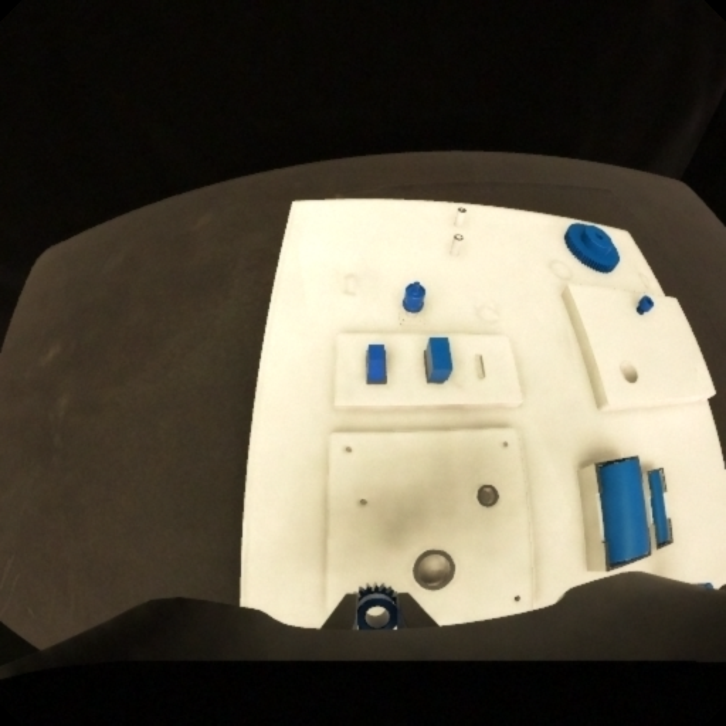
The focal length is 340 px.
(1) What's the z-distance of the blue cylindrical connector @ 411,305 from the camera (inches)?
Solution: Approximately 8.6 in.
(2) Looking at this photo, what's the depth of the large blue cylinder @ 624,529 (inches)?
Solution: The depth is 5.3 in.
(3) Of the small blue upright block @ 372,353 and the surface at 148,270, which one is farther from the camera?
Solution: The farther one is the surface at 148,270.
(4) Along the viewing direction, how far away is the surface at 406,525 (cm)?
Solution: Roughly 16.3 cm from the viewpoint.
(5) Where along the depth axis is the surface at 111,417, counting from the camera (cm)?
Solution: Around 20.4 cm.
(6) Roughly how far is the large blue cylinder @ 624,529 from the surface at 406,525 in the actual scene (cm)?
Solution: Close to 12.6 cm.
